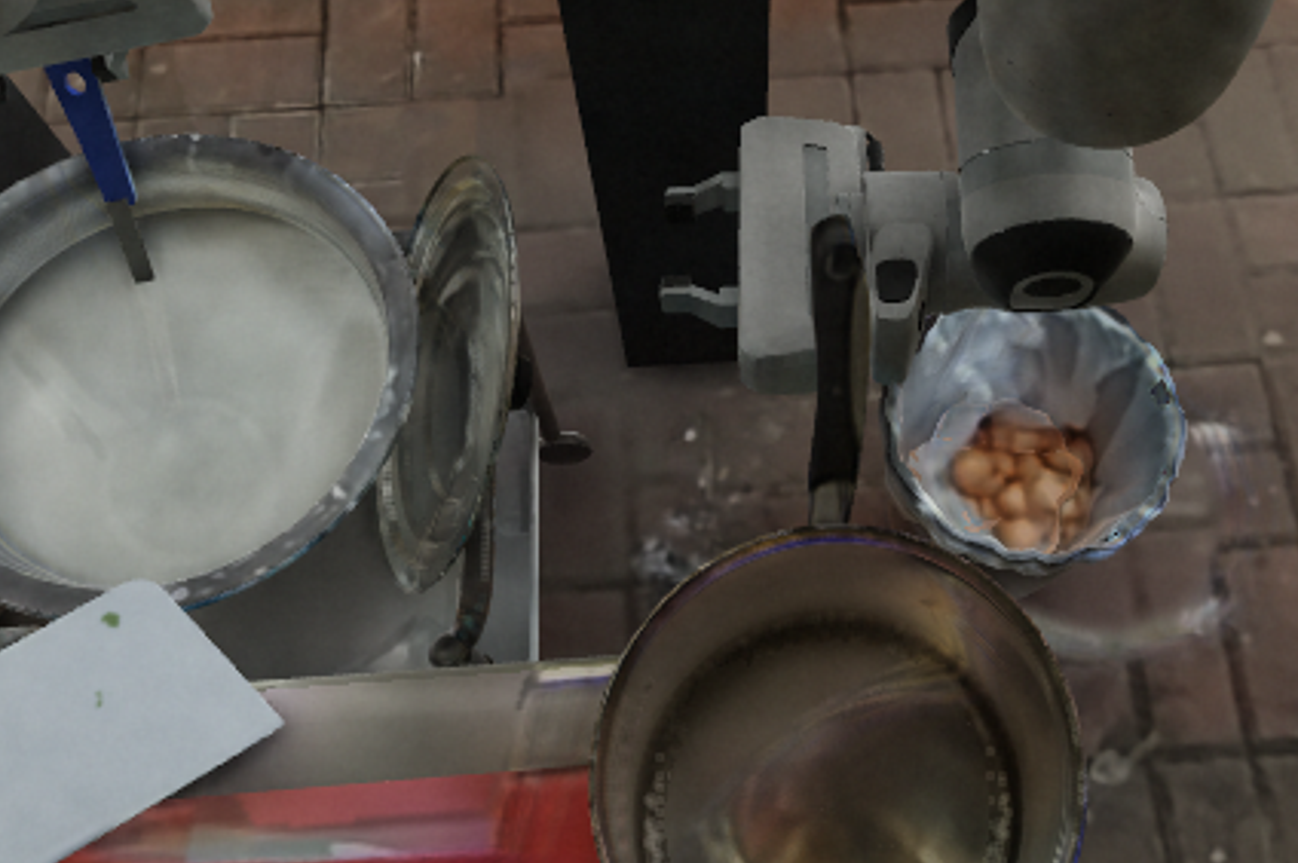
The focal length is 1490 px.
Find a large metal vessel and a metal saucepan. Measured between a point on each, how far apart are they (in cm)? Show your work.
Large metal vessel: pixel (246, 359), depth ≈ 91.2 cm
Metal saucepan: pixel (782, 846), depth ≈ 59.5 cm
Gap in the image plane ≈ 38.8 cm
Depth gap = 91.2 - 59.5 = 31.7 cm
Straight-line distance = √(gap in the image plane² + depth gap²) = √(38.8² + 31.7²) = 50.1 cm
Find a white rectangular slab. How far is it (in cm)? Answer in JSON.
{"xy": [136, 726], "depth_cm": 59.3}
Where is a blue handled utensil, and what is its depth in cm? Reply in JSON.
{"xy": [117, 185], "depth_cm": 90.5}
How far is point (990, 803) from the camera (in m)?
0.608
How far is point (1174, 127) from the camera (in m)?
0.585
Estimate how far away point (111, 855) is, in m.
0.574
